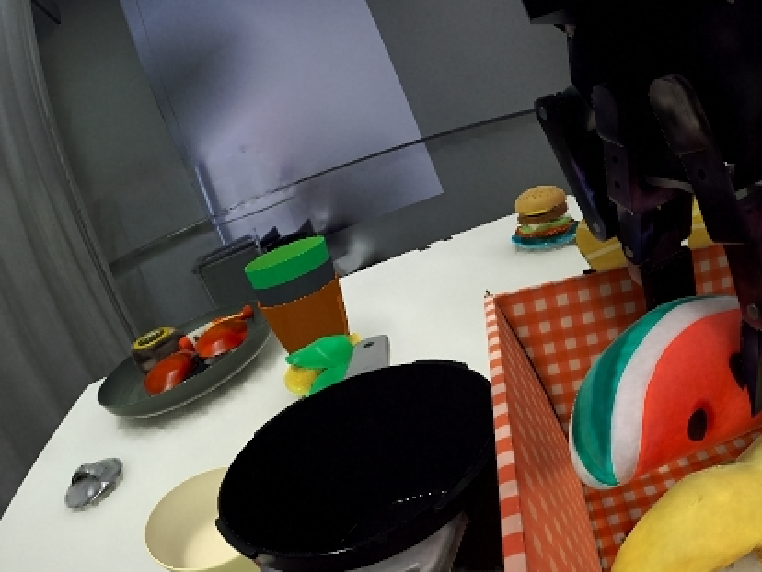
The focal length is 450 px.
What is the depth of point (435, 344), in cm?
39.6
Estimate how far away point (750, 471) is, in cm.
10.4
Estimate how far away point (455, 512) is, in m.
0.12
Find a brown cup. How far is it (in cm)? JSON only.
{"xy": [319, 278], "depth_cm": 36.5}
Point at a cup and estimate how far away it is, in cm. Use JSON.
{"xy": [304, 260], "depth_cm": 35.2}
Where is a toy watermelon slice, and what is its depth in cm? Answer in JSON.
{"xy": [617, 433], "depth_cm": 10.9}
